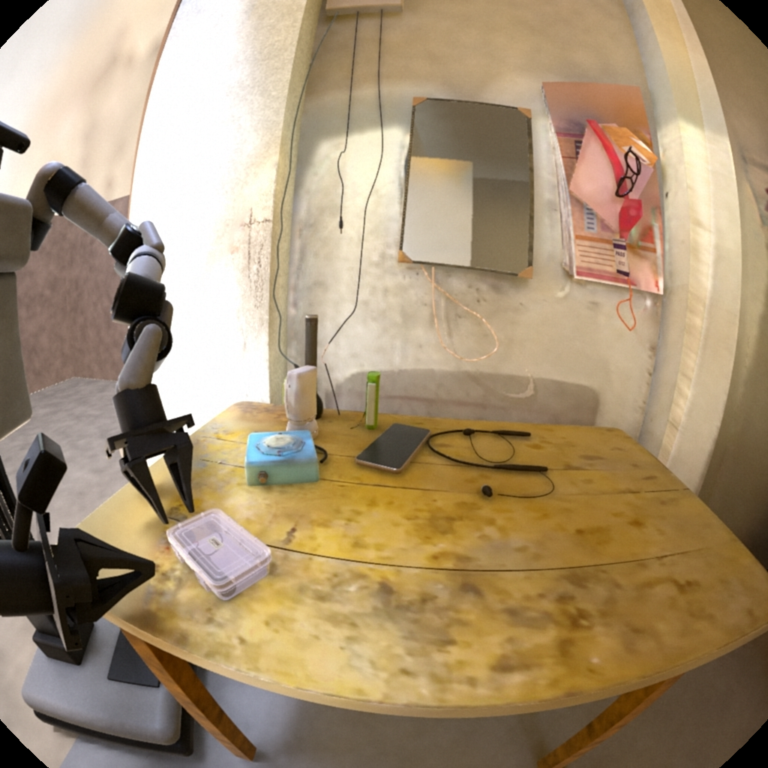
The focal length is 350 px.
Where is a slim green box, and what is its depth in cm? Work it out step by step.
Position in the image: (373, 418)
Endpoints: (365, 422), (380, 374)
Size in pixels = √((380 − 365)² + (422 − 374)²) = 50 px
True size ≈ 9.8 cm
Distance from the camera = focal length × true size / size in pixels = 350 × 9.8 / 50 = 68.6 cm
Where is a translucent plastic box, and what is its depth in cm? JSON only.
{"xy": [229, 571], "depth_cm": 25.9}
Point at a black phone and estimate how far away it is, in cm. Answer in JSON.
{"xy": [396, 442], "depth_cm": 58.2}
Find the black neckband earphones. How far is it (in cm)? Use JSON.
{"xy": [526, 467], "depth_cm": 50.7}
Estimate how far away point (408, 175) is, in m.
0.73
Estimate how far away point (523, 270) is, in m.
0.74
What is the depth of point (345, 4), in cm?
57.0
